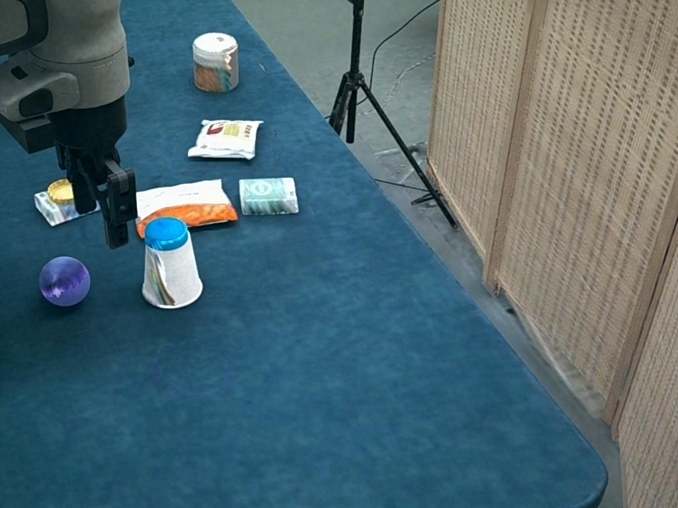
- Distance of the purple ball at (73, 281) from camera < 50 cm? Yes or no?
- No
- how far the point at (184, 27) from the lamp stand at (345, 95)
- The distance separating the point at (184, 27) and the lamp stand at (345, 95) is roughly 57 cm.
- Distance, the blue lid at (168, 237) to the cylindrical container at (214, 72)?
- A straight line from the blue lid at (168, 237) to the cylindrical container at (214, 72) would be 51 cm long.
- Estimate how far from the lens the lamp stand at (345, 95) is.
- The lamp stand at (345, 95) is at a depth of 223 cm.
- Farther one, the blue lid at (168, 237) or the cylindrical container at (214, 72)?
- Of the two, the blue lid at (168, 237) and the cylindrical container at (214, 72), the farther is the cylindrical container.
- What depth would a depth sensor at the camera report for the point at (551, 473)?
- Along the camera's viewing axis, the point at (551, 473) is 97 cm out.
- Determine whether the white snack packet at (236, 135) is positioned at a distance of less than 200 cm from the camera. Yes or no?
- Yes
